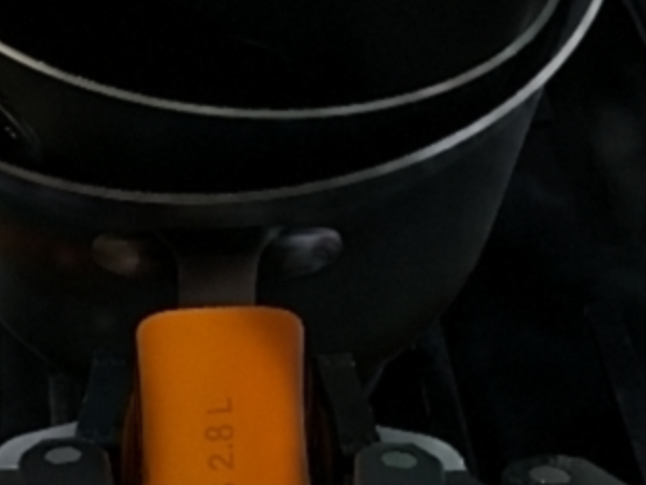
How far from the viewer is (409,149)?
0.265 meters

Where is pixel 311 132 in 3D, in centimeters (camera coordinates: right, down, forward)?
(-0.2, -2.3, 24.3)

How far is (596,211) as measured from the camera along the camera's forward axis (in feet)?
1.576

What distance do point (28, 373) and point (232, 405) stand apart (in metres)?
0.275

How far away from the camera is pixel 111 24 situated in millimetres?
402

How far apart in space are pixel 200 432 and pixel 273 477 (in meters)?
0.014

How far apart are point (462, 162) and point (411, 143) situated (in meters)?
0.012

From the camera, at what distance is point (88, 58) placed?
1.305 ft

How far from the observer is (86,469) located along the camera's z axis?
0.151 m

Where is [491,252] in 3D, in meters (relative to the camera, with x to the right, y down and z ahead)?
(0.065, 0.003, 0.469)

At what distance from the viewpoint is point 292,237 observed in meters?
0.247

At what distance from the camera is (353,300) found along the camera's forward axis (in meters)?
0.287

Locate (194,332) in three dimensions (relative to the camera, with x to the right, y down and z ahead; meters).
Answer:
(-0.021, 0.015, 0.192)

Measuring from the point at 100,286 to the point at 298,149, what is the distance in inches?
2.33

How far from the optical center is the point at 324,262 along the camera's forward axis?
25.7 cm

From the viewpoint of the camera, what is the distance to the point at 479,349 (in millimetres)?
445

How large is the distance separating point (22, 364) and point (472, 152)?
236 millimetres
